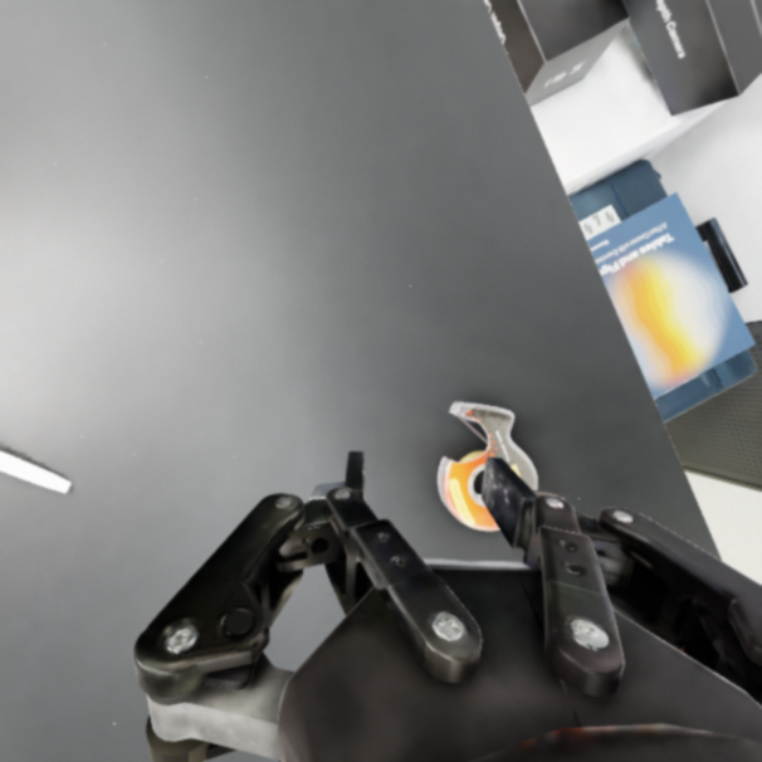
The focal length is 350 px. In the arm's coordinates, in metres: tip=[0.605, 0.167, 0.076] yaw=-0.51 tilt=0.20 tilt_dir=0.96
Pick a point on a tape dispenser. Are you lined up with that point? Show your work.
Tape dispenser: at (450, 491)
Where the gripper would land: (396, 438)
Gap right in the image: about 0.037 m
Gap up in the image: about -0.033 m
Image right, in the arm's axes = (cos(yaw), sin(yaw)) = (cos(-0.51), sin(-0.51)) = (0.873, -0.488)
Image up, in the arm's axes = (-sin(yaw), cos(yaw)) = (0.488, 0.873)
Move = gap right * image right + gap up * image up = 0.037 * (0.873, -0.488) + (-0.033) * (0.488, 0.873) = (0.016, -0.047) m
New position = tip + move = (0.605, 0.167) + (0.016, -0.047) = (0.621, 0.120) m
Distance to move = sqrt(0.016^2 + (-0.047)^2) = 0.050 m
Lined up (within 0.02 m)? 0.050 >= 0.02, so no
